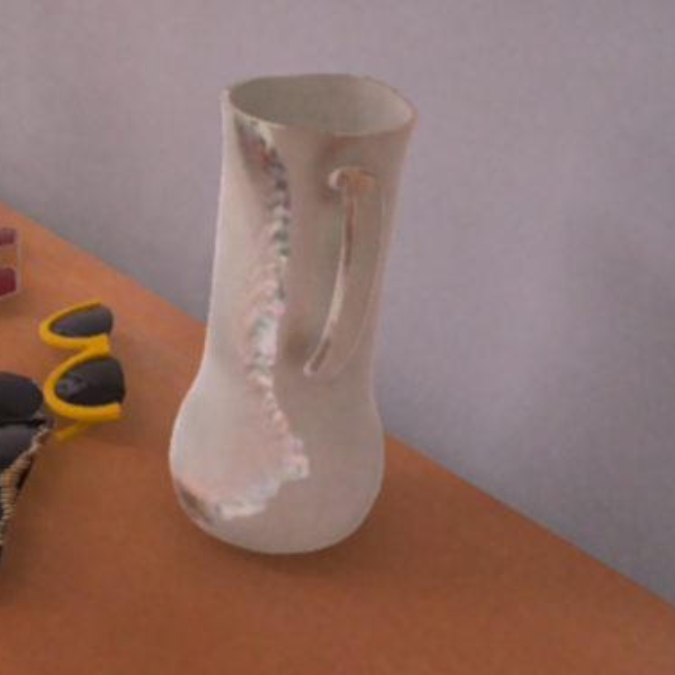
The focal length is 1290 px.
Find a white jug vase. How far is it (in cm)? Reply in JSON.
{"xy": [327, 214], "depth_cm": 53.3}
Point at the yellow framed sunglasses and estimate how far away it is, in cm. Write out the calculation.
Pixel: (88, 390)
Endpoints: (48, 375), (120, 362)
Span in pixels = sqrt((120 - 48)^2 + (375 - 362)^2) = 73 px
Real span: about 4.1 cm
Distance from the camera = focal length * real span / span in pixels = 1290 * 4.1 / 73 = 72.5 cm
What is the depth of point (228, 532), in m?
0.61
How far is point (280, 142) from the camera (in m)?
0.52
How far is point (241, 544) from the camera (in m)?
0.61
